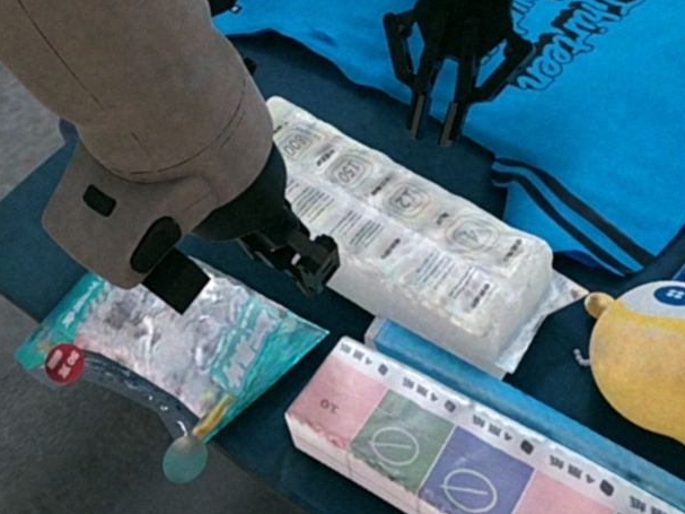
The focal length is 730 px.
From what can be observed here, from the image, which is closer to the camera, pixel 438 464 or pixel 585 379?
pixel 438 464

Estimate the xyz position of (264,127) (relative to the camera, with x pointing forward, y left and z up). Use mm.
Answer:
(377, 41, 68)

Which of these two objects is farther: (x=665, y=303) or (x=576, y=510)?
(x=665, y=303)

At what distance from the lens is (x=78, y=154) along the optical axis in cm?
37.5

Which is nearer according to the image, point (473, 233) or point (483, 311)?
point (483, 311)

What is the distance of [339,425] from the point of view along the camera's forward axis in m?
0.499

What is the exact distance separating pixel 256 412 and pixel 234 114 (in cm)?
29.0

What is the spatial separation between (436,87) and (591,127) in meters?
0.160

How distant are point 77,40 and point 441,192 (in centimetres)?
37.2

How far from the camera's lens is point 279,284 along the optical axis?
63.5 cm

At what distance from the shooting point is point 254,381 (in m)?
0.556

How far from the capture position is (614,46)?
0.774 meters

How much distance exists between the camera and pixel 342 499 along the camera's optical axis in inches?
20.54

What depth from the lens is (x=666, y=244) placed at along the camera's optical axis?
0.623 metres

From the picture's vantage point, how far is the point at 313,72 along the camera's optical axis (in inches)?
31.47

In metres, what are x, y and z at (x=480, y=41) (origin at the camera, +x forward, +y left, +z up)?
(0.594, -0.113, 0.177)

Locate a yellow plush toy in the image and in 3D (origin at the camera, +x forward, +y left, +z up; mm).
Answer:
(661, 374), at (472, -203, -74)

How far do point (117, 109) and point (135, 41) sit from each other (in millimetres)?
34
